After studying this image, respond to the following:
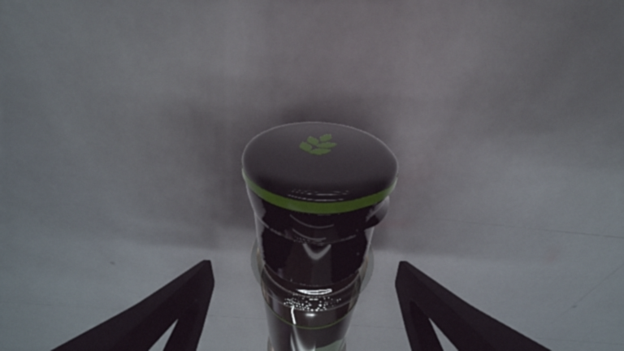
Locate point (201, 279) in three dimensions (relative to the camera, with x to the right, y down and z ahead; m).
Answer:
(-0.041, 0.039, 0.091)

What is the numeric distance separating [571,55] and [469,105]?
0.03m

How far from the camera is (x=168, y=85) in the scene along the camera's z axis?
0.254ft

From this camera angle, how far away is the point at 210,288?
101mm

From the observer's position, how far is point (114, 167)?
0.306 ft

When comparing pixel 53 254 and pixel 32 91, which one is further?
pixel 53 254

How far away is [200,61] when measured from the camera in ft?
0.24

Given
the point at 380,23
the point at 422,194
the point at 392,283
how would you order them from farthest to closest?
the point at 392,283 → the point at 422,194 → the point at 380,23

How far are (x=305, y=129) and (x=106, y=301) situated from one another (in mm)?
160

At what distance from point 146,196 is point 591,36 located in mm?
159

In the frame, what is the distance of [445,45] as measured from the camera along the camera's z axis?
71mm

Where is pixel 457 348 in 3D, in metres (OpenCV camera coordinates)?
(0.039, 0.046, 0.065)

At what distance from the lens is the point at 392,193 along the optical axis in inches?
3.92

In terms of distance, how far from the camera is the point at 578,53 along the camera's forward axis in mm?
72

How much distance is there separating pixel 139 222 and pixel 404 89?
0.394 feet

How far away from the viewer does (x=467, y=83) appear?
77 mm

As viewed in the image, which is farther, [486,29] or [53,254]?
[53,254]
